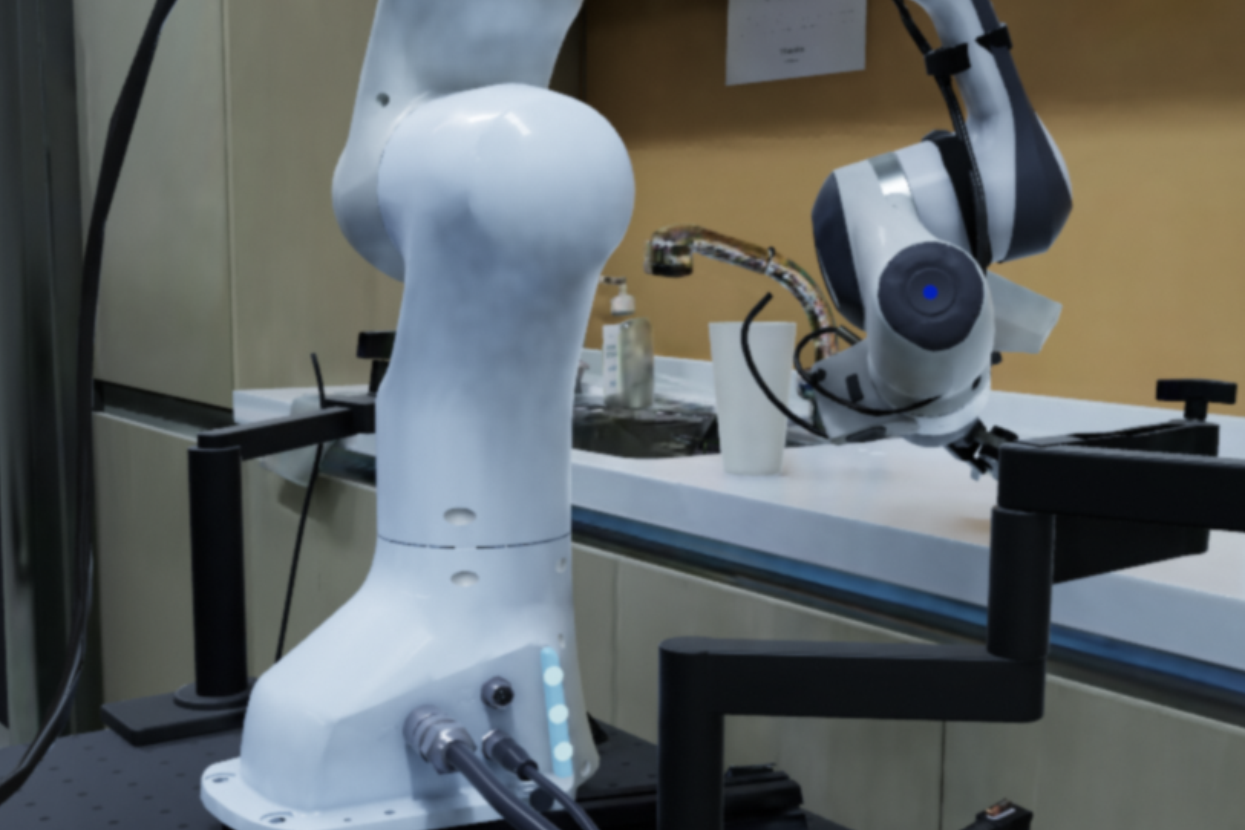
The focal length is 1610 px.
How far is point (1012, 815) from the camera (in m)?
0.857
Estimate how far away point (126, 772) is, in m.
1.017
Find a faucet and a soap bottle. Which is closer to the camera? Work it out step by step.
Faucet: at (673, 248), depth ≈ 194.0 cm
Soap bottle: at (619, 356), depth ≈ 236.0 cm
Comparison: 194.0 < 236.0
Answer: faucet
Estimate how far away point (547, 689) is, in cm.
89.0
